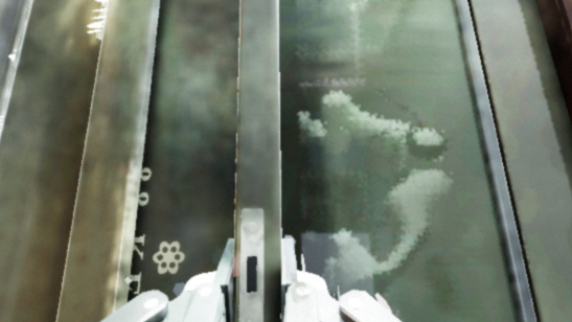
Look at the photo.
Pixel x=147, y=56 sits eighteen centimetres from the camera.
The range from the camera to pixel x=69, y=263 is fifteen centimetres.
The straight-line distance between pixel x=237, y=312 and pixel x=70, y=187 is fourteen centimetres.
